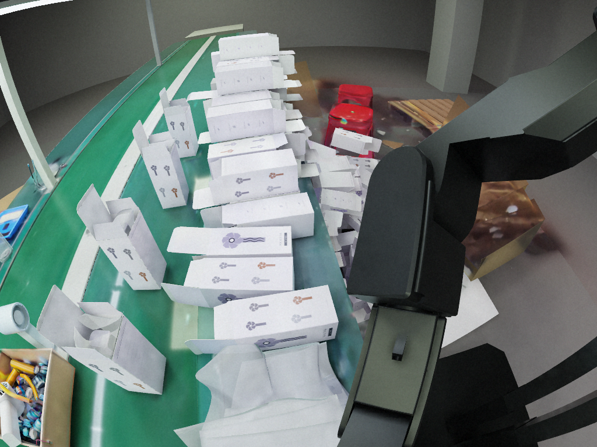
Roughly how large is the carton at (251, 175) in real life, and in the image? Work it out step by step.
Real size ≈ 19.3 cm
Edges: (208, 183), (297, 167)
Size in pixels = √((297 - 208)² + (183 - 167)²) = 90 px
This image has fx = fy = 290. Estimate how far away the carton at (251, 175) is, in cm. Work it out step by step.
Depth = focal length × real size / size in pixels = 290 × 19.3 / 90 = 62.2 cm
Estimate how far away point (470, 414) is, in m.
0.59
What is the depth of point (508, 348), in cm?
109.1
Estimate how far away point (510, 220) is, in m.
1.31
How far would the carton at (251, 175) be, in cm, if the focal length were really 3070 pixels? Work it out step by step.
Depth = focal length × real size / size in pixels = 3070 × 19.3 / 90 = 658.3 cm
